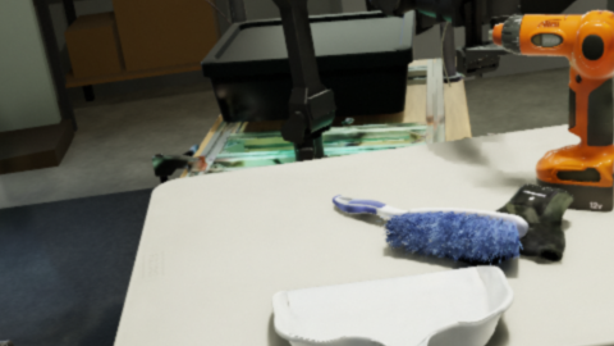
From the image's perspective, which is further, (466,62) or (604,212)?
(466,62)

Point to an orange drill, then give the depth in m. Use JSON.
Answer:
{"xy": [564, 36], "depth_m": 1.025}

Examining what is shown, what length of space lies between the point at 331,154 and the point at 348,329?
0.80 meters

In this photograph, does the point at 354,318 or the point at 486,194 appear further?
the point at 486,194

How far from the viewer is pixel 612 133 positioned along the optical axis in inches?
41.88

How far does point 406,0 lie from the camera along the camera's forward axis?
4.207ft

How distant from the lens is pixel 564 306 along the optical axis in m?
0.89

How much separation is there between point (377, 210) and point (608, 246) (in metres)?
0.29

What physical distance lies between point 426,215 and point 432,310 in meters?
0.14

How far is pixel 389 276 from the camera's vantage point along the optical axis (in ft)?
3.27

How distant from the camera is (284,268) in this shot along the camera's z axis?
1.04 m

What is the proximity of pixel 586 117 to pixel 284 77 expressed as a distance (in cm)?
88.9

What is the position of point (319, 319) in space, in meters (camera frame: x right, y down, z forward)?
(0.013, 0.162, 0.921)

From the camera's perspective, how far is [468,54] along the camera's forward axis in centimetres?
118.1

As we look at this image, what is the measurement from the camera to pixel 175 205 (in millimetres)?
1269

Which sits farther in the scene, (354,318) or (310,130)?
(310,130)

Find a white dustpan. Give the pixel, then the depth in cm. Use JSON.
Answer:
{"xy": [397, 337], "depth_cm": 87.2}

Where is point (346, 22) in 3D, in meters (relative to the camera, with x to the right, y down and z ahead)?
(0.097, -0.376, 2.091)

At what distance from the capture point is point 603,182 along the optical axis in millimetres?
1066
